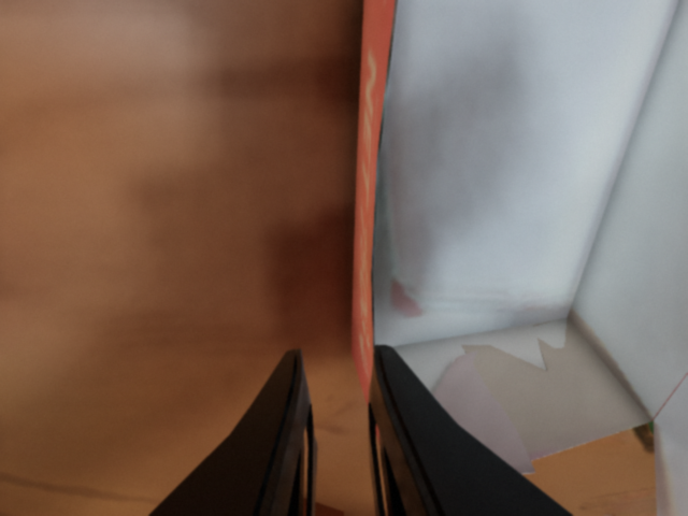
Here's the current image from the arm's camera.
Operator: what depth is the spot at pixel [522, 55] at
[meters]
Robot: 0.15 m
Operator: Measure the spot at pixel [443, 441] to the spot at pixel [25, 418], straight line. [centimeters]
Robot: 19 cm
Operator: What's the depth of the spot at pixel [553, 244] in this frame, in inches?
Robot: 8 in
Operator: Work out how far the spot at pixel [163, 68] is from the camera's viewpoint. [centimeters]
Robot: 13 cm
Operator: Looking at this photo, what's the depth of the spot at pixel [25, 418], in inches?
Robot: 7 in
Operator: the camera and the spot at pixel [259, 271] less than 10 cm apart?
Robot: no
